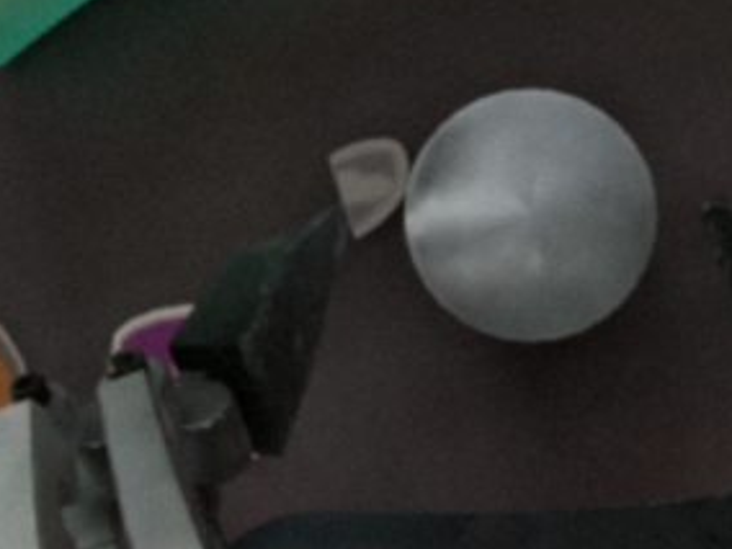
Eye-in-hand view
Euclidean distance the grey ball located at (521, 176) to the spot at (331, 498): 12.4cm
the spot at (712, 68)–the spot at (671, 130) distance: 2.2cm
the spot at (485, 421) compared to the grey ball located at (521, 176), nearer: the grey ball located at (521, 176)
which farther the spot at (331, 498) vs the spot at (694, 465): the spot at (331, 498)
deeper of the spot at (671, 130) and the spot at (302, 163): the spot at (302, 163)
the spot at (712, 68) distance to camera: 14.2cm
